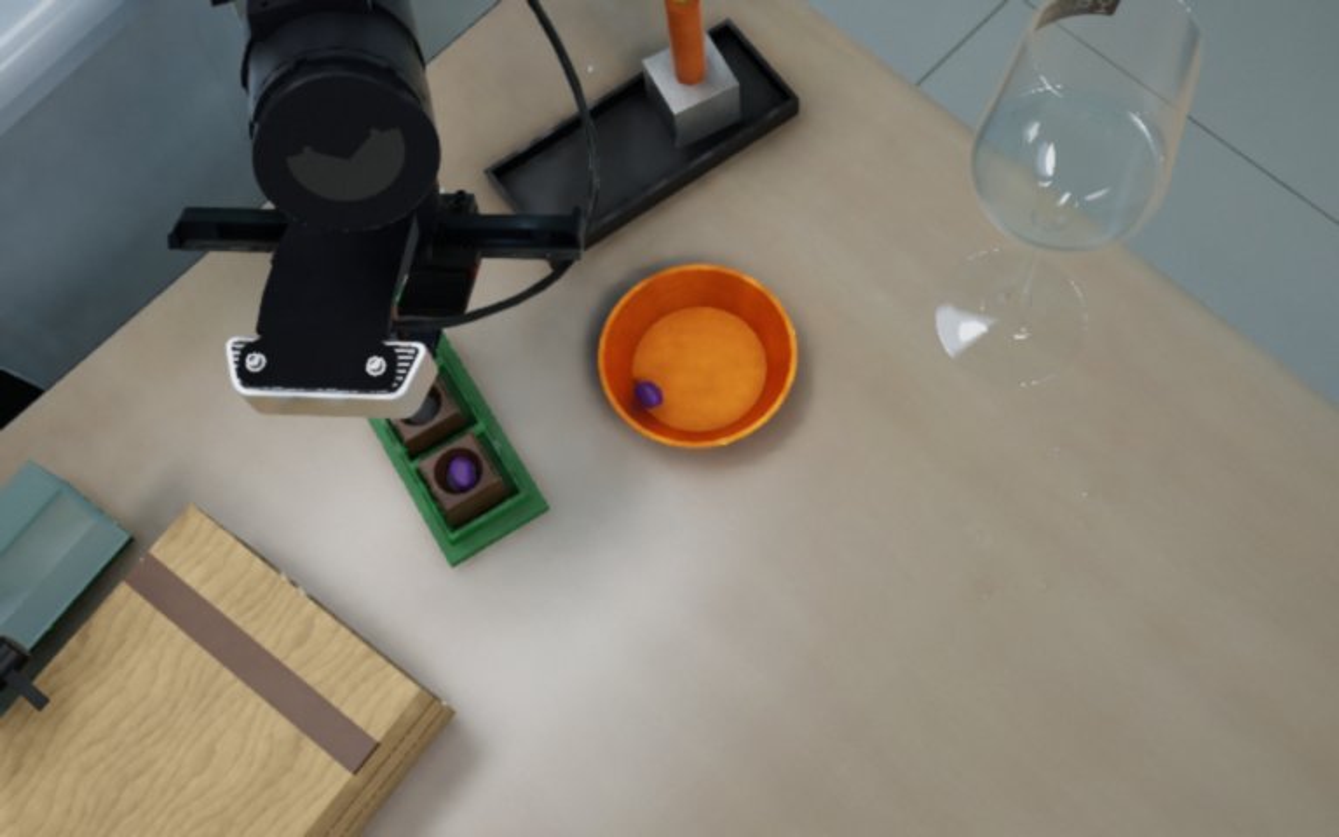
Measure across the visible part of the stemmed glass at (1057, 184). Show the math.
Physical size: about 7.2 cm
Edge pixels: (969, 159), (1155, 212)
Size in pixels = sqrt((1155 - 969)^2 + (212 - 159)^2) = 193 px
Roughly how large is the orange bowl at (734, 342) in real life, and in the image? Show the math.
Physical size: about 9.5 cm
Edge pixels: (598, 356), (796, 356)
Size in pixels = 796 - 598 = 198 px
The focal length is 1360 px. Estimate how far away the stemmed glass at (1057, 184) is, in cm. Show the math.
Distance from the camera = focal length * physical size / size in pixels = 1360 * 7.2 / 193 = 50.7 cm
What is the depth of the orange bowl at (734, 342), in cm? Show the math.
Distance from the camera = focal length * physical size / size in pixels = 1360 * 9.5 / 198 = 65.3 cm
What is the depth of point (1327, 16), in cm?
157.4
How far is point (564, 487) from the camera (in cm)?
65.6
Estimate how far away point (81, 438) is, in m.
0.68
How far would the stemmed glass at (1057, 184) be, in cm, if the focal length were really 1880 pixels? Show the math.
Distance from the camera = focal length * physical size / size in pixels = 1880 * 7.2 / 193 = 70.1 cm
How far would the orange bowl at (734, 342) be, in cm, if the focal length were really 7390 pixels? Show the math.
Distance from the camera = focal length * physical size / size in pixels = 7390 * 9.5 / 198 = 354.6 cm
